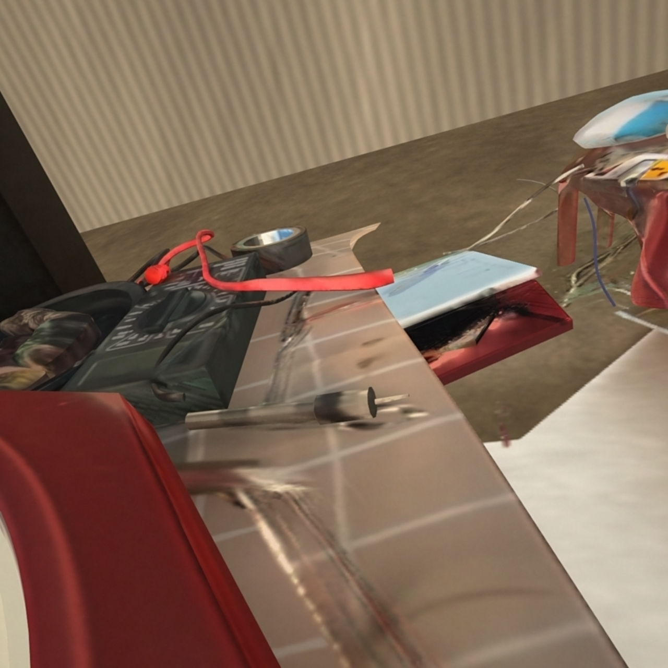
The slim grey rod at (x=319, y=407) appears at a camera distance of 0.19 m.
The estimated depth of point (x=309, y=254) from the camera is 0.37 m.
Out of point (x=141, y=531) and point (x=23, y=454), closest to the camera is point (x=141, y=531).
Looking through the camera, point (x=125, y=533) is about 0.11 m away.
